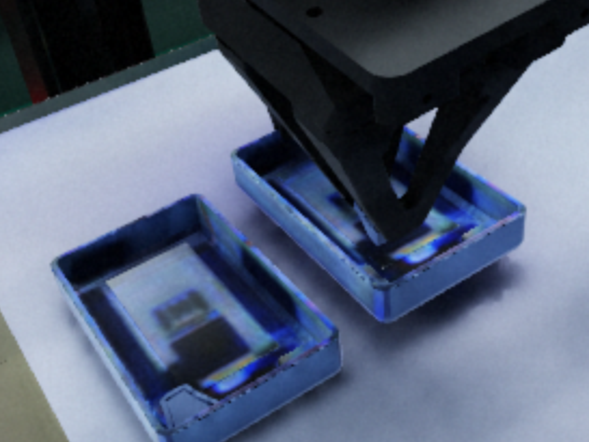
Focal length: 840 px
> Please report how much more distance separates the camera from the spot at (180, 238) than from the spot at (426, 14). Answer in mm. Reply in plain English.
195 millimeters, approximately.
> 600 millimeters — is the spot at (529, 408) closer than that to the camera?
Yes.
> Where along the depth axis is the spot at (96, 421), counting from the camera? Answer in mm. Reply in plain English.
Somewhere near 302 millimeters.
